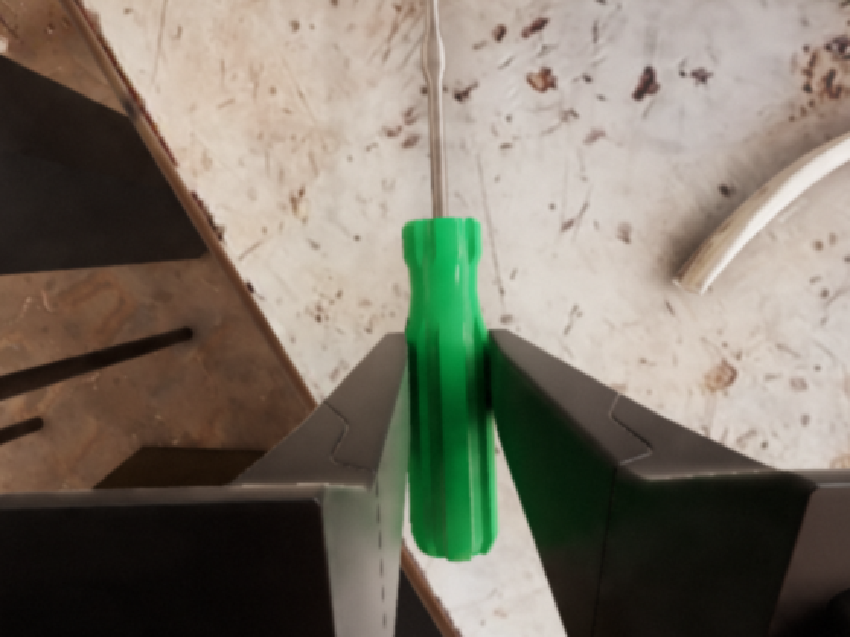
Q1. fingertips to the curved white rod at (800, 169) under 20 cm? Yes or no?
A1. Yes

